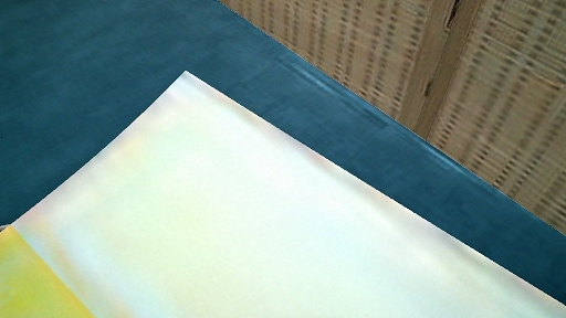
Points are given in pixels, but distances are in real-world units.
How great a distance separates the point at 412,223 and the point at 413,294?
26mm

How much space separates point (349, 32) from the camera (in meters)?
0.737

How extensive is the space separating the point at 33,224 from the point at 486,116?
0.595 metres

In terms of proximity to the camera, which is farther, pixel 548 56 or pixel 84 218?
pixel 548 56

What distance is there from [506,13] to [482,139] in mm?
185

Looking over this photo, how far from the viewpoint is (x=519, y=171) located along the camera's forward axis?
624 mm

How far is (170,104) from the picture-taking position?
0.202 meters

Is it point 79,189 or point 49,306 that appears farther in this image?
point 79,189

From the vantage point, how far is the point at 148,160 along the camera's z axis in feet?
0.621

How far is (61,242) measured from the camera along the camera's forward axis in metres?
0.171

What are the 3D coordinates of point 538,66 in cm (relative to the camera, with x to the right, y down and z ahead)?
(30.5, -11.0, 53.5)

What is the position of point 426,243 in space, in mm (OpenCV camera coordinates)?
(51, 30, 160)

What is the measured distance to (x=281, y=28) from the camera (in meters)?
0.851

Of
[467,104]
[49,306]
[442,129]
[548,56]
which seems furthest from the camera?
[442,129]

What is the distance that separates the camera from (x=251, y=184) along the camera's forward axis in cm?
17.9

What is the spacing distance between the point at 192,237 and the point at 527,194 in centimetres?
59.5

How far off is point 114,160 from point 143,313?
6.8 centimetres

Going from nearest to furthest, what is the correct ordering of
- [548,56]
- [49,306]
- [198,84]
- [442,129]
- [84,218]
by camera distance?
[49,306] < [84,218] < [198,84] < [548,56] < [442,129]

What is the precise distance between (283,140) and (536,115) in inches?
19.58

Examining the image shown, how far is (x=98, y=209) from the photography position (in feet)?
0.586

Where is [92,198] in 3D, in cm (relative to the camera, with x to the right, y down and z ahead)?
(-7.7, 1.6, 18.2)

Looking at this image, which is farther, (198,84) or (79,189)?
(198,84)

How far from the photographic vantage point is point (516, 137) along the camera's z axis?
0.602m
